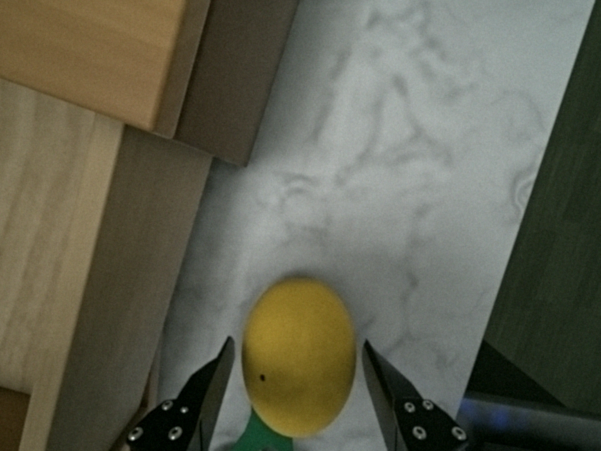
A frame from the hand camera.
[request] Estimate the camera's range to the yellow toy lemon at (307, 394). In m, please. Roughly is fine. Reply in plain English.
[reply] The camera depth at the yellow toy lemon at (307, 394) is 0.15 metres.
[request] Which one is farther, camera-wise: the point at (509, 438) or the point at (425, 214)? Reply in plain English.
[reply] Between the point at (509, 438) and the point at (425, 214), the more distant from the lens is the point at (509, 438).
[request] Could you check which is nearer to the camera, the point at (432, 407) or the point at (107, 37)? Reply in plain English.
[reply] In this photo, of the point at (432, 407) and the point at (107, 37), the one closer to the camera is the point at (107, 37).
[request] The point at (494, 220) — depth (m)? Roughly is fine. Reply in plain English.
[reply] The point at (494, 220) is at a depth of 0.20 metres.
